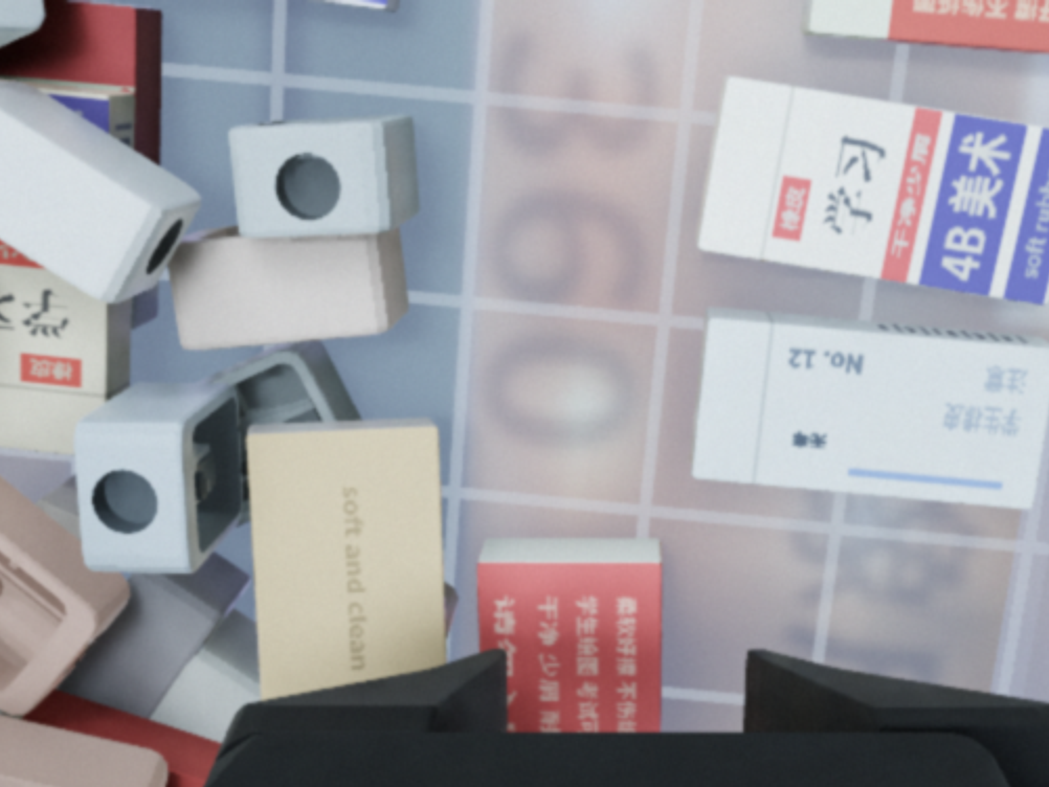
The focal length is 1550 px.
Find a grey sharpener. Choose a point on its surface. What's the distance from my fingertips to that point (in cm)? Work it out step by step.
Where the fingertips would meet: at (625, 692), depth ≈ 22.0 cm
Grey sharpener: at (375, 160), depth ≈ 19.4 cm
Ahead = object depth - fingertip depth = 19.4 - 22.0 = -2.6 cm
Right of the fingertips ≈ -3.2 cm
Down from the fingertips ≈ -7.0 cm
Distance = sqrt(ahead^2 + right^2 + down^2) = sqrt((-2.6)^2 + (-3.2)^2 + (-7.0)^2) = 8.1 cm
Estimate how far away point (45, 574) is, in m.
0.202
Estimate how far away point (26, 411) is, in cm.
21.2
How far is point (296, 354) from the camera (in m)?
0.216
